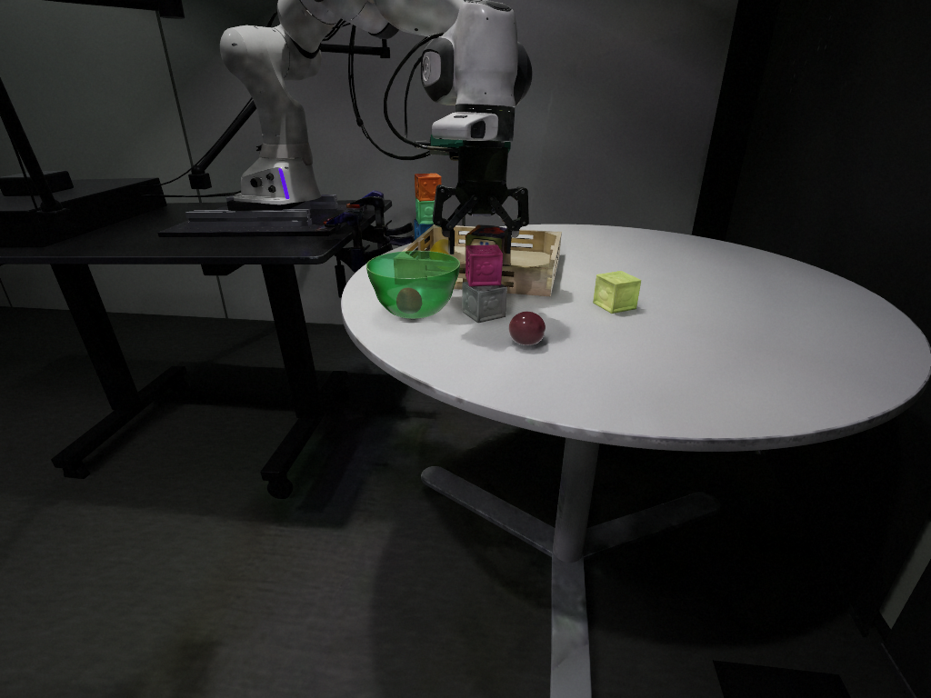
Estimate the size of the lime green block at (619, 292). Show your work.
Real size ~ 7.5 cm
Opposite edges: (594, 289), (639, 295)
Apparent size = sqrt((639 - 594)**2 + (295 - 289)**2) = 45 px
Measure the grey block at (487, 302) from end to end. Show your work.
Real size ~ 7.5 cm
Opposite edges: (461, 301), (506, 303)
Apparent size = sqrt((506 - 461)**2 + (303 - 301)**2) = 45 px
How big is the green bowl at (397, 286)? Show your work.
Real size ~ 13.0 cm
Opposite edges: (372, 284), (454, 284)
Apparent size = 454 - 372 = 82 px
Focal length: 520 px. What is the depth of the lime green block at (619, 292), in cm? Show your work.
Depth = focal length * real size / apparent size = 520 * 7.5 / 45 = 86.7 cm
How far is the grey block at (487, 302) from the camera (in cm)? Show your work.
Depth = focal length * real size / apparent size = 520 * 7.5 / 45 = 86.7 cm
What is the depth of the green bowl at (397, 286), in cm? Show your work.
Depth = focal length * real size / apparent size = 520 * 13.0 / 82 = 82.4 cm
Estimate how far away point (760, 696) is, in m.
1.027
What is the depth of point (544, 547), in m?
1.329
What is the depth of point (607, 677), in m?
1.060
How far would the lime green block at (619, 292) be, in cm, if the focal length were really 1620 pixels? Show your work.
Depth = focal length * real size / apparent size = 1620 * 7.5 / 45 = 270.0 cm
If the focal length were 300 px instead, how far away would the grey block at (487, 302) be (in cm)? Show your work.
Depth = focal length * real size / apparent size = 300 * 7.5 / 45 = 50.0 cm
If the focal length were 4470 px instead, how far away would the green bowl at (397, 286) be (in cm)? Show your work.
Depth = focal length * real size / apparent size = 4470 * 13.0 / 82 = 708.7 cm
